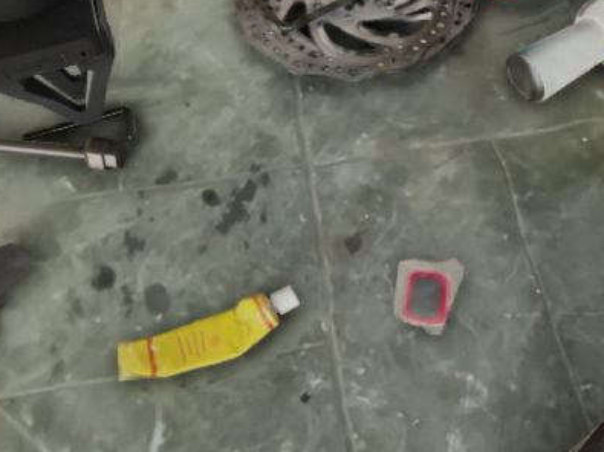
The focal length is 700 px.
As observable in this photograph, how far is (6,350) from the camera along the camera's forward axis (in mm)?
380

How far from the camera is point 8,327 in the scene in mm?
387

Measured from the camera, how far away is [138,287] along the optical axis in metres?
0.392

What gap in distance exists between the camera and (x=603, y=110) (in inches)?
16.61

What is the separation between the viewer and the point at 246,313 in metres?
0.366

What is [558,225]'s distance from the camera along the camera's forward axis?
0.385m

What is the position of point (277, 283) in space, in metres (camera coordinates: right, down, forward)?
(-0.012, 0.031, 0.386)

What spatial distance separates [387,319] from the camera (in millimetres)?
368

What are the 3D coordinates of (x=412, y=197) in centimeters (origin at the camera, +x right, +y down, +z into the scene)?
(6.6, -1.7, 40.4)

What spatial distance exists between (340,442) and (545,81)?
0.771ft

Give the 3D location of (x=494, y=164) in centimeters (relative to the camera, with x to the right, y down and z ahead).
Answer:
(11.7, -3.7, 41.0)

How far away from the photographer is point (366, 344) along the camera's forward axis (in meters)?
0.363

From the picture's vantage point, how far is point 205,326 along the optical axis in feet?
1.220
